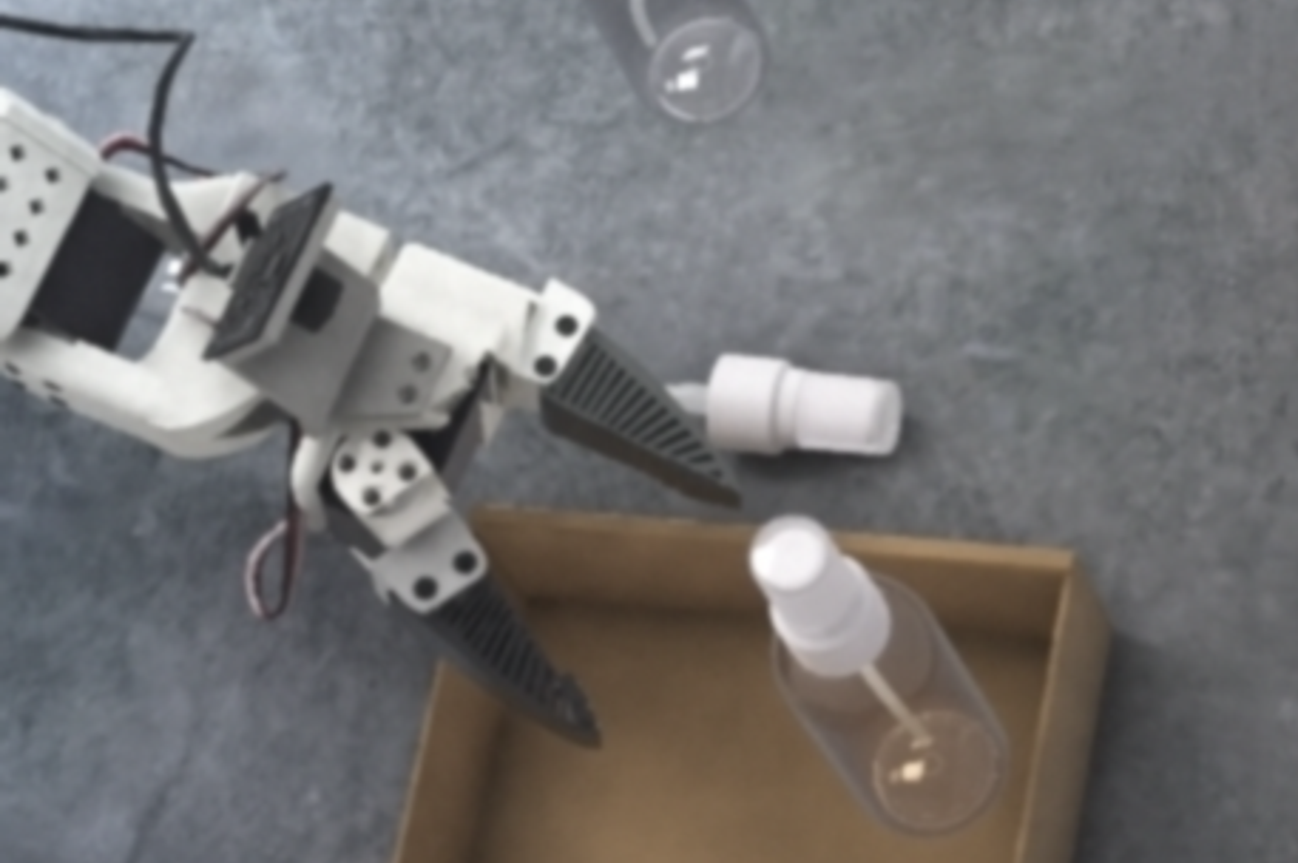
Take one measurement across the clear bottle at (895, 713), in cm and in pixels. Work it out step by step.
True size: about 3.7 cm
Edges: (829, 757), (965, 668)
Size in pixels = sqrt((965 - 829)^2 + (757 - 668)^2) = 163 px
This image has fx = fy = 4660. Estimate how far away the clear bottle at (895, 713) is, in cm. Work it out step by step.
Distance from the camera = focal length * true size / size in pixels = 4660 * 3.7 / 163 = 105.8 cm
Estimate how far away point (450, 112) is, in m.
1.229
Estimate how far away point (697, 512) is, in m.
1.162
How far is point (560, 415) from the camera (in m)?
1.069
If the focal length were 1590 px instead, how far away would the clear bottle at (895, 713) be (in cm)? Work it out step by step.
Distance from the camera = focal length * true size / size in pixels = 1590 * 3.7 / 163 = 36.1 cm
